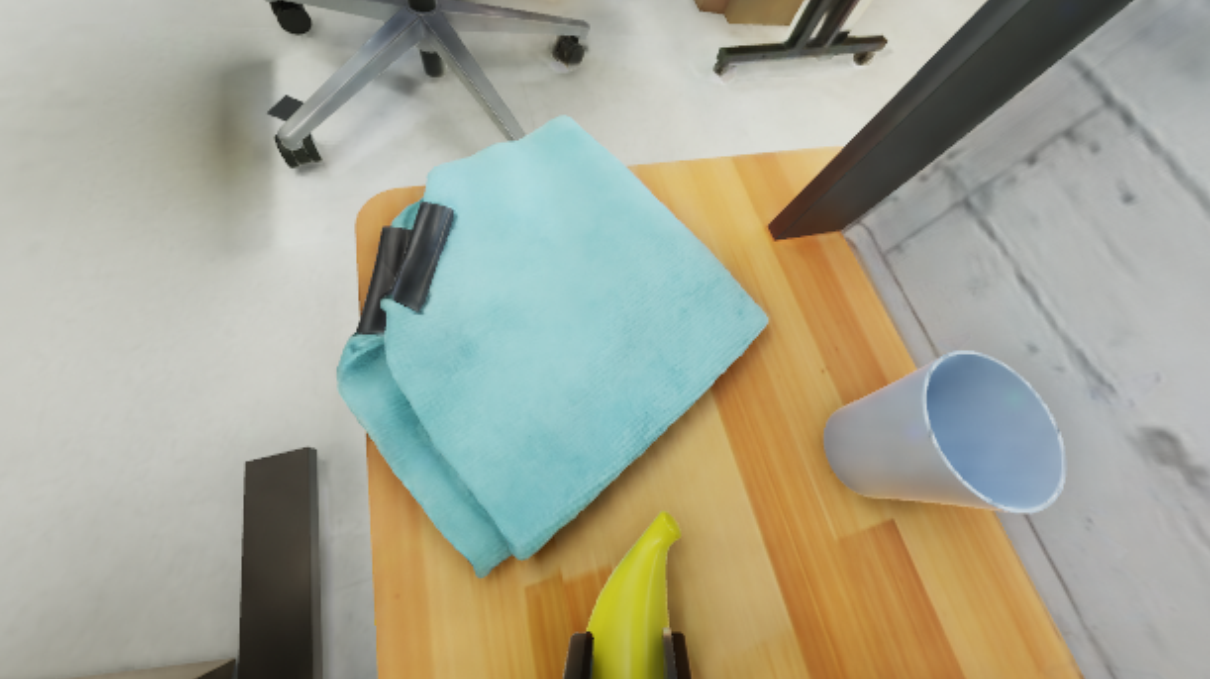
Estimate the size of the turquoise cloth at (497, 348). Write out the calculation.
True size ~ 15.6 cm
Edges: (384, 457), (655, 198)
Size in pixels = sqrt((655 - 384)**2 + (457 - 198)**2) = 375 px
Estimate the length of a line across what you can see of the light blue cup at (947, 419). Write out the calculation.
True size ~ 5.0 cm
Edges: (939, 502), (955, 350)
Size in pixels = sqrt((955 - 939)**2 + (502 - 350)**2) = 153 px
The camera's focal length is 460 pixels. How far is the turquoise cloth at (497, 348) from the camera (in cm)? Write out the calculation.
Depth = focal length * true size / size in pixels = 460 * 15.6 / 375 = 19.1 cm
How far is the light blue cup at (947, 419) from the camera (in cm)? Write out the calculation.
Depth = focal length * true size / size in pixels = 460 * 5.0 / 153 = 15.0 cm
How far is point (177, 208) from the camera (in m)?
0.76
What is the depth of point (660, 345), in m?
0.20
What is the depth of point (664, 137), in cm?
105.8
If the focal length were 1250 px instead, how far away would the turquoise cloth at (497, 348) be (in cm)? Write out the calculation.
Depth = focal length * true size / size in pixels = 1250 * 15.6 / 375 = 52.0 cm
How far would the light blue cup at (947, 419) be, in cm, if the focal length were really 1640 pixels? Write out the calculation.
Depth = focal length * true size / size in pixels = 1640 * 5.0 / 153 = 53.6 cm
